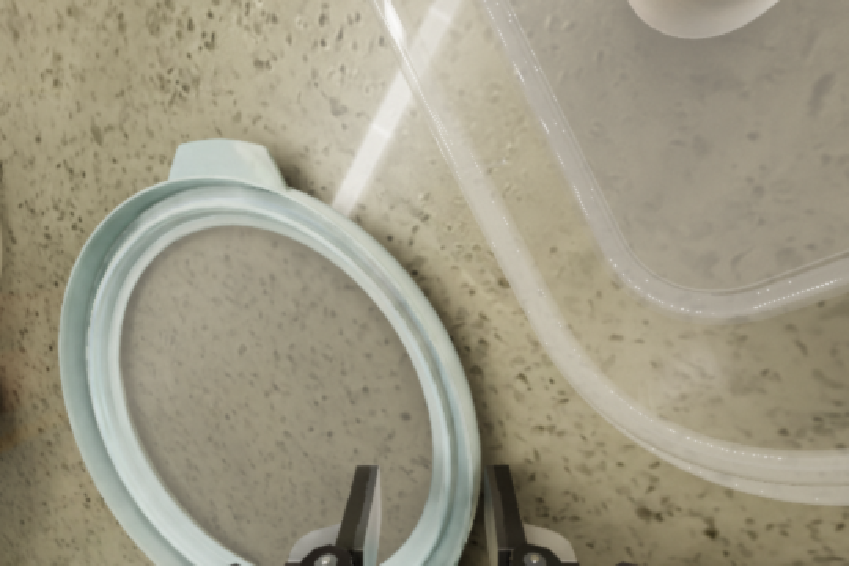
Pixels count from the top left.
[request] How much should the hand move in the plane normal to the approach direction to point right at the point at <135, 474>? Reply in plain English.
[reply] In the gripper's frame, pointing the fingers straight at the point at <135, 474> calls for a shift of 13.8 cm to the left and 3.4 cm down.
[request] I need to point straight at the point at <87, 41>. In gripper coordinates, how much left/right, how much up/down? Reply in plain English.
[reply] To center the point at <87, 41> on the tool axis, the gripper moves 13.6 cm to the left and 15.2 cm up.
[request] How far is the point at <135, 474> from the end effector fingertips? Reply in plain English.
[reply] From the end effector fingertips to the point at <135, 474> it is 15.6 cm.
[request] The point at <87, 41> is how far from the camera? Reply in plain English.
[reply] From the viewpoint of this photo, the point at <87, 41> is 18.8 cm away.
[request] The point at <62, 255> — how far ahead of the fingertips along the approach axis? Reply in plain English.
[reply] Along the gripper's pointing direction, the point at <62, 255> lies ahead of the fingertips by 8.1 cm.
